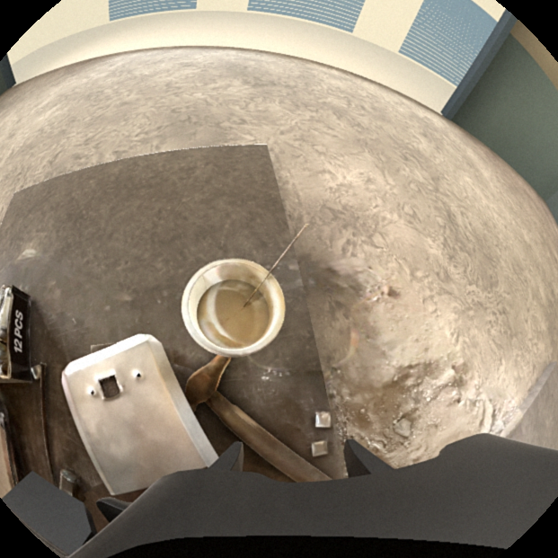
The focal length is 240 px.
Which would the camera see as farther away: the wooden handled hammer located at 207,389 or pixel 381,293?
That's pixel 381,293.
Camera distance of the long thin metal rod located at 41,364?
Maybe 22.3 cm.
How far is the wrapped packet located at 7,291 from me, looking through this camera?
It's 20.7 cm away.
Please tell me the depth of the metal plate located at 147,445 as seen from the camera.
Somewhere near 18.7 cm.
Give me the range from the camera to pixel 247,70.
About 81.2 cm from the camera.
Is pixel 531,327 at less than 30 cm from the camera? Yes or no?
No.
